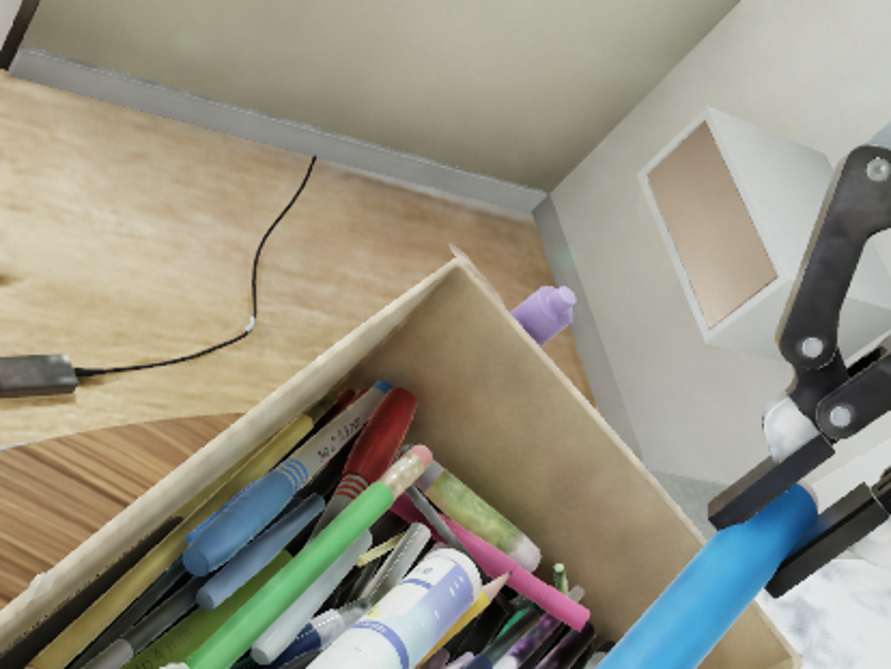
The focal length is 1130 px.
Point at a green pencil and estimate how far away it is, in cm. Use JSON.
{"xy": [403, 470], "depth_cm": 40.5}
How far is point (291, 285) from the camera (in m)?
1.883
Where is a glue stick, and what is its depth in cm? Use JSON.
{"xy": [425, 622], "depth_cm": 36.9}
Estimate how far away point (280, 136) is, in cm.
203.7
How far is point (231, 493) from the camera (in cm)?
37.4
